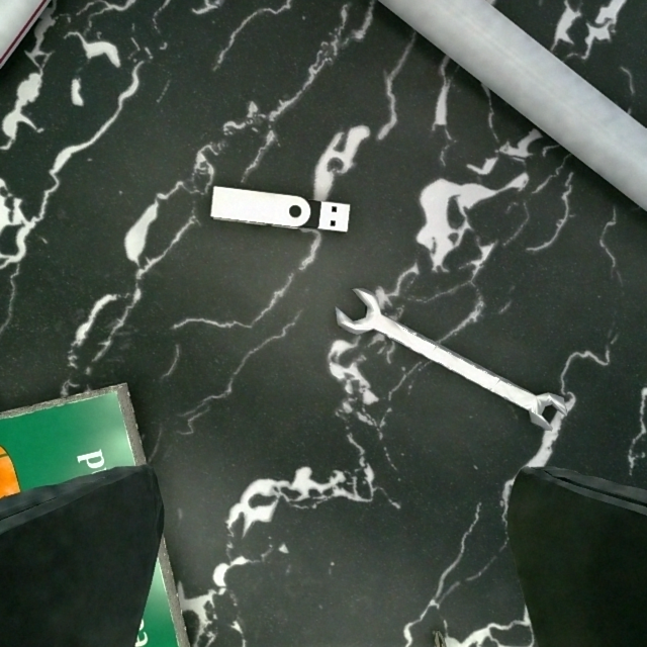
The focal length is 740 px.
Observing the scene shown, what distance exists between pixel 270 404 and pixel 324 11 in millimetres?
171

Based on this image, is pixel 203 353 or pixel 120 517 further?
pixel 203 353

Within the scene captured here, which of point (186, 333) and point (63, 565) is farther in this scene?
point (186, 333)

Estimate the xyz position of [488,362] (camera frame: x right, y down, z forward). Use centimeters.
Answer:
(7.3, 1.7, 32.5)

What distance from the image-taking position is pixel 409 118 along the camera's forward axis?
1.054ft

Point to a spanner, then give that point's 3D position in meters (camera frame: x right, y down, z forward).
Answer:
(444, 360), at (0.052, 0.016, 0.320)

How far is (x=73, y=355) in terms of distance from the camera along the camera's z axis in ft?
1.022

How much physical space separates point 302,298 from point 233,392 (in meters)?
0.050

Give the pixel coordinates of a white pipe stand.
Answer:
(573, 100)

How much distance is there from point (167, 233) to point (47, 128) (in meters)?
0.066

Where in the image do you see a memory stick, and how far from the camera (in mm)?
(304,209), 310 mm

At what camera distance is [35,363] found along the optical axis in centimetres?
31.0

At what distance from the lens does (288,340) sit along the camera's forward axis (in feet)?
1.044

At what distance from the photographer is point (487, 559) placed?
0.326 meters

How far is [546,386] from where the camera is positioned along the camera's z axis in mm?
327

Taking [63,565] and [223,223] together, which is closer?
[63,565]

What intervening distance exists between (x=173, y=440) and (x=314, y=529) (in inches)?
2.85

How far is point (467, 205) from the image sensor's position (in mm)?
324

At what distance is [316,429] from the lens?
1.049ft

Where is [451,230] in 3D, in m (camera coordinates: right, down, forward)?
(0.056, -0.041, 0.323)
